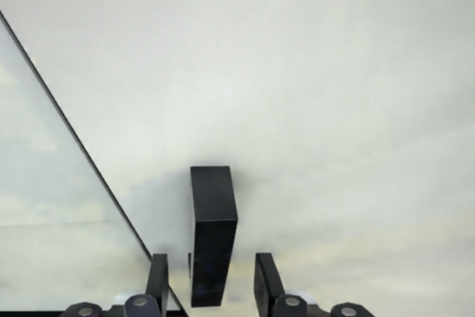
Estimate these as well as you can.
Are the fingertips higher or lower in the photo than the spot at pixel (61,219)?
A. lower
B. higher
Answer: A
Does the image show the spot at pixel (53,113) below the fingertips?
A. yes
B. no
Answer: B
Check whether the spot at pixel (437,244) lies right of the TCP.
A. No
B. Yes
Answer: B
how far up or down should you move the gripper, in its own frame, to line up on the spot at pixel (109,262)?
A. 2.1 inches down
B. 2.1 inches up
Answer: A
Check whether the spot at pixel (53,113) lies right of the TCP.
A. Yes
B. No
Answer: B
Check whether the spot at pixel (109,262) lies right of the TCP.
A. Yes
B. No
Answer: B
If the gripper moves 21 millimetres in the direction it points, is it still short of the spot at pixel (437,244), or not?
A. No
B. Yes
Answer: B
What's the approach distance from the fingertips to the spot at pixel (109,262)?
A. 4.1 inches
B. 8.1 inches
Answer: A
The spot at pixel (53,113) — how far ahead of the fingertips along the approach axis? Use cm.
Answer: 1.3 centimetres
